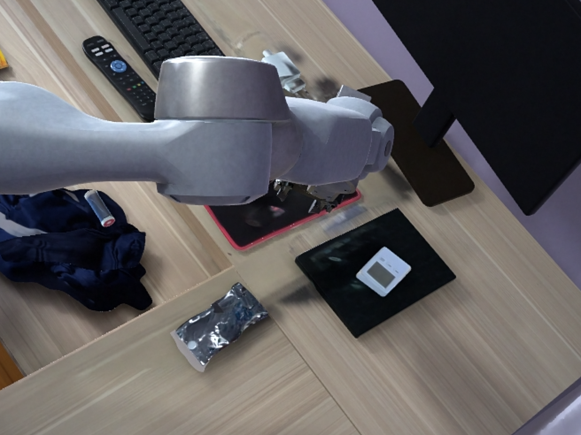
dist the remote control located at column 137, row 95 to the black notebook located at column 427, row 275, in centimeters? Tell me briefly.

Looks like 52 centimeters.

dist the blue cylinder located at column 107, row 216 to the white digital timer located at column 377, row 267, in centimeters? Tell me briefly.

Looks like 40 centimeters.

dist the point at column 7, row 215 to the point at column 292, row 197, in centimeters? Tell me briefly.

Looks like 42 centimeters.

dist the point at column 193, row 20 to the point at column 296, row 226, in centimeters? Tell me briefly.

Looks like 40 centimeters.

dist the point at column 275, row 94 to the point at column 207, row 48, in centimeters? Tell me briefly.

Looks like 83 centimeters.

